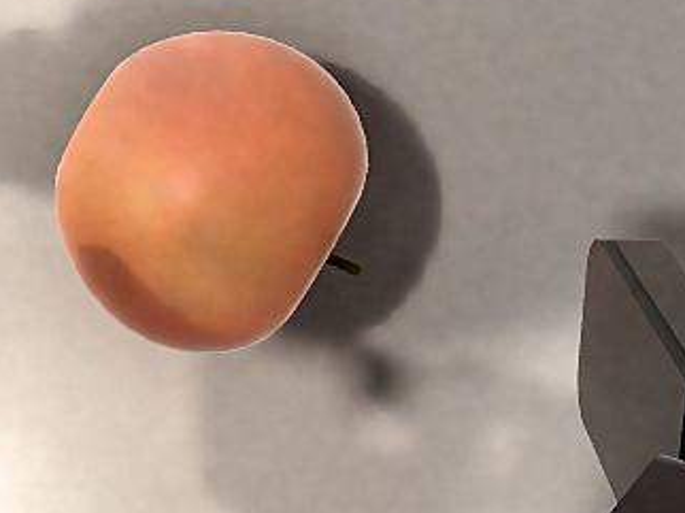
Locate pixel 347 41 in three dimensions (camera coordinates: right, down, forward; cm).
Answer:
(0.1, -3.4, 22.0)

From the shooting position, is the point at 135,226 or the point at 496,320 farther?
the point at 496,320

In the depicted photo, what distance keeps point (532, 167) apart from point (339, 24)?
4.0cm

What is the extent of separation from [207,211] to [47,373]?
74 millimetres

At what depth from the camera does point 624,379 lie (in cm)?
14.1

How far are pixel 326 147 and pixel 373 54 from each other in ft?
0.128

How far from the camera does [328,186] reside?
0.186 m

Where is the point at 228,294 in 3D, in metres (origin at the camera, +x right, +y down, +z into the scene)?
(-0.015, 0.005, 0.184)

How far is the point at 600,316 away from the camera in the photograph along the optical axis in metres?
0.150

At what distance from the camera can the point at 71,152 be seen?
0.190m

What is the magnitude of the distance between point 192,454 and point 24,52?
0.078 metres

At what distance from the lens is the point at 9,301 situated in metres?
0.234

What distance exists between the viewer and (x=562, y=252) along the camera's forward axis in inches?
9.29

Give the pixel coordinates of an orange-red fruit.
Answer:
[207, 218]

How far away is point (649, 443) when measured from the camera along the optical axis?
0.132 m

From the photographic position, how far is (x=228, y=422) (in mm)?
245
